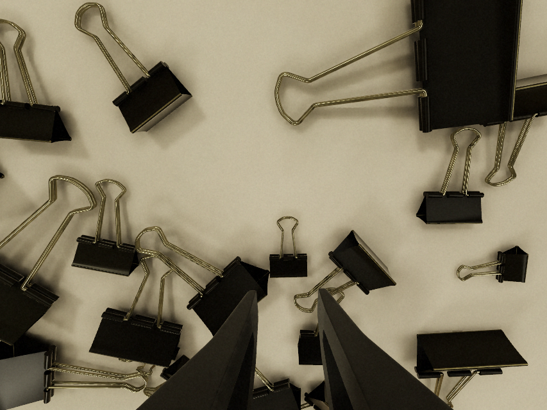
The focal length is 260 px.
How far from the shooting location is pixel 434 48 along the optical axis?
8.4 centimetres

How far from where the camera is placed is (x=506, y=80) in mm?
76

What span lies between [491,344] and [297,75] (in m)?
0.190

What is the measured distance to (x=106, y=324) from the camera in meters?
0.148

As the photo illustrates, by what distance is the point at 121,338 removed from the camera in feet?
0.486

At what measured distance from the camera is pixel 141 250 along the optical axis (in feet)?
0.420

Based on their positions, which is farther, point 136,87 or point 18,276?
point 18,276

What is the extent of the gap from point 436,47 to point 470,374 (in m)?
0.192

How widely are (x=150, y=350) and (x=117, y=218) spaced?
7.9 cm

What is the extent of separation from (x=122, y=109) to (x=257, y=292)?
9.7 cm

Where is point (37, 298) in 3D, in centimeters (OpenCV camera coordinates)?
(-11.8, 4.7, 14.0)

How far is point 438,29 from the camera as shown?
8.1 cm

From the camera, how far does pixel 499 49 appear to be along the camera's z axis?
7.5 centimetres

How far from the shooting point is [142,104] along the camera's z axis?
0.101m

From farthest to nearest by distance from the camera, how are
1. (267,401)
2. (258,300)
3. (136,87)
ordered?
(267,401)
(258,300)
(136,87)

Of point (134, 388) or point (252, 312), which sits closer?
point (252, 312)

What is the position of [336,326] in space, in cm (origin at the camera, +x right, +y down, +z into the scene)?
(1.8, 3.5, 7.2)
